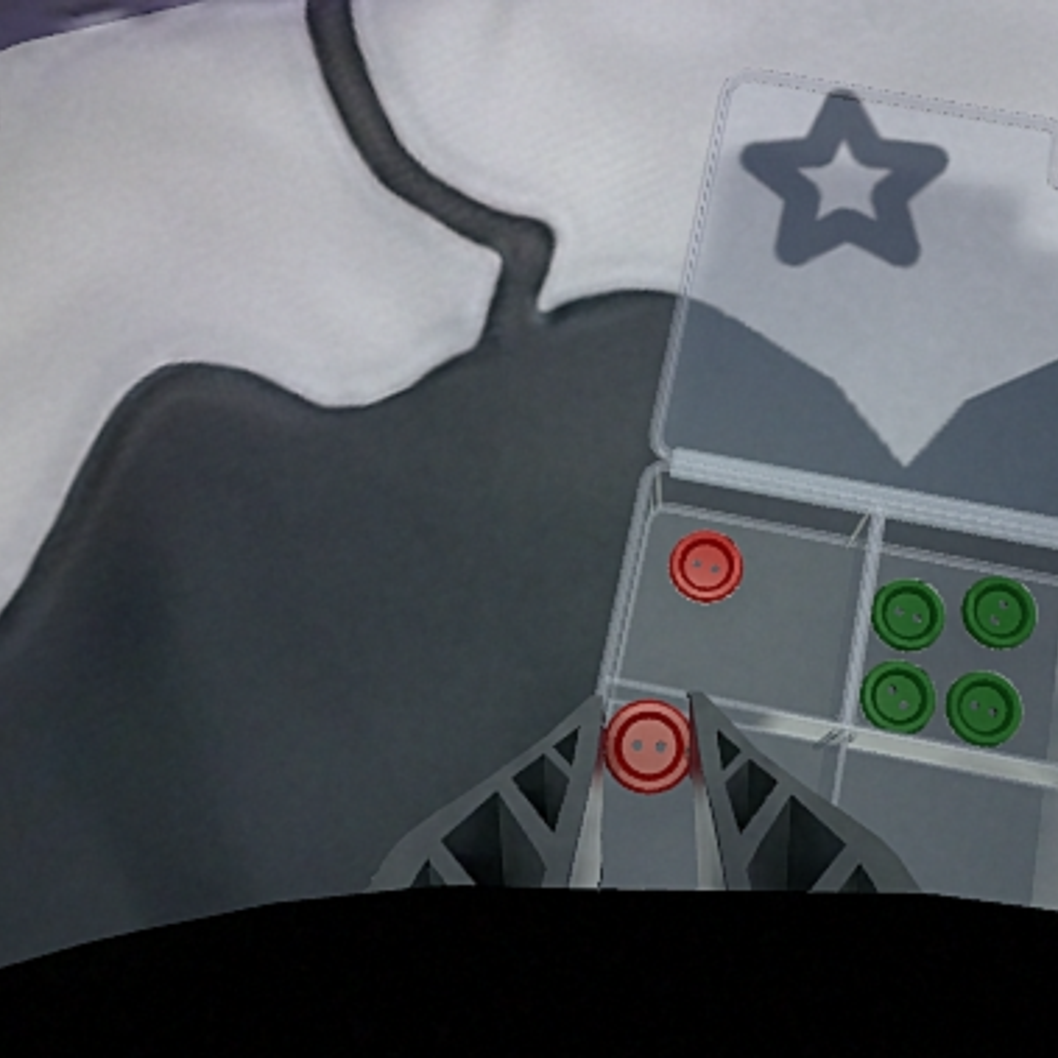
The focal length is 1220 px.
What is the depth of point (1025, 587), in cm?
18.3
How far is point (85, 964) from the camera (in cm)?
1.7
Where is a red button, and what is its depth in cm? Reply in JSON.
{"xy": [626, 763], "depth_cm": 14.7}
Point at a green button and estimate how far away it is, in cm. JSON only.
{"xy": [897, 626], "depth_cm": 18.2}
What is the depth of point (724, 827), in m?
0.109
